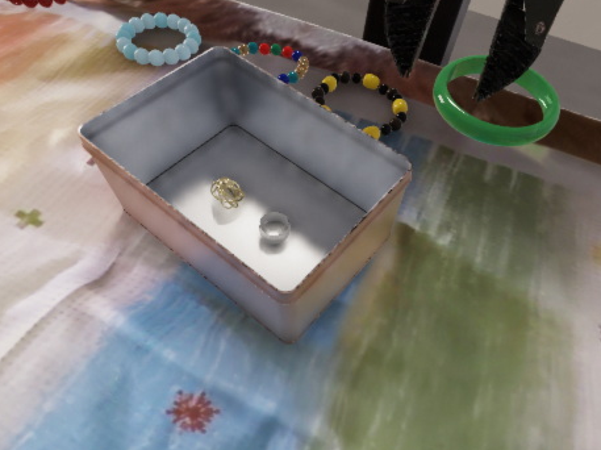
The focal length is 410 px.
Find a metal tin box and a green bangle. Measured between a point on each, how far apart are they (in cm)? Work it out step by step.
Metal tin box: pixel (363, 178), depth ≈ 25.1 cm
Green bangle: pixel (480, 133), depth ≈ 23.2 cm
Gap across the image ≈ 6.9 cm
Depth gap = 25.1 - 23.2 = 1.9 cm
Straight-line distance = sqrt(gap across the image^2 + depth gap^2) = sqrt(6.9^2 + 1.9^2) = 7.2 cm
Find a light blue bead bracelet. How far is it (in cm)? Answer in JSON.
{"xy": [141, 54], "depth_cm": 33.0}
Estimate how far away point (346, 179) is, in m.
0.26
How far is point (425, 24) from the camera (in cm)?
21.9
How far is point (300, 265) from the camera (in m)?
0.25
